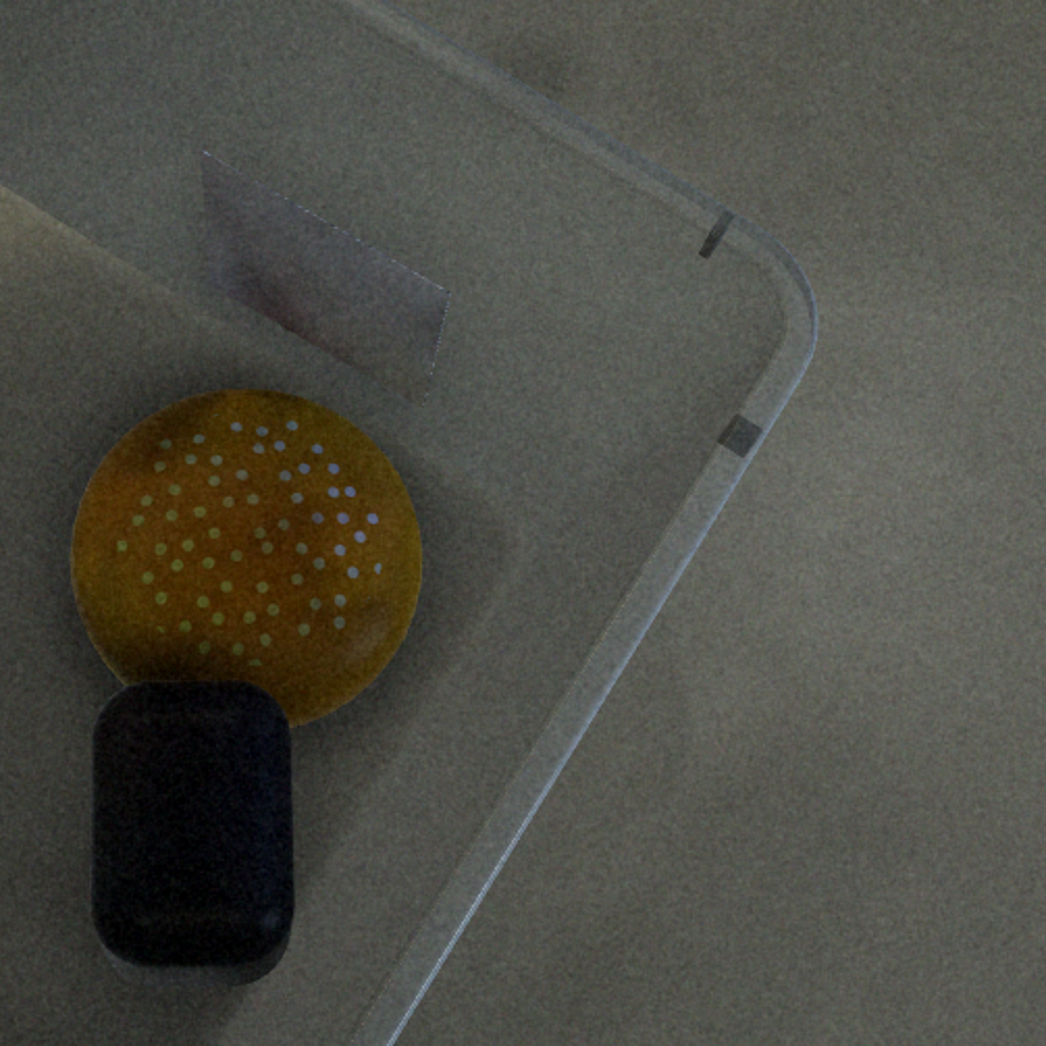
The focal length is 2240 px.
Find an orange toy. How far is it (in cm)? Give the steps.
Position in the image: (238, 545)
Opposite edges: (79, 507), (417, 592)
Span in the image = √((417 - 79)² + (592 - 507)²) = 349 px
Actual span ≈ 6.8 cm
Depth = focal length · actual span / span in the image = 2240 · 6.8 / 349 = 43.6 cm
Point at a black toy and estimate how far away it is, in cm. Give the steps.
Position in the image: (154, 868)
Opposite edges: (193, 680), (193, 987)
Span in the image = 987 - 680 = 307 px
Actual span ≈ 5.7 cm
Depth = focal length · actual span / span in the image = 2240 · 5.7 / 307 = 41.6 cm
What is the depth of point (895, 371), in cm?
48.5
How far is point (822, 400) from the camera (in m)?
0.481
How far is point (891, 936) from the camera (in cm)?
44.8
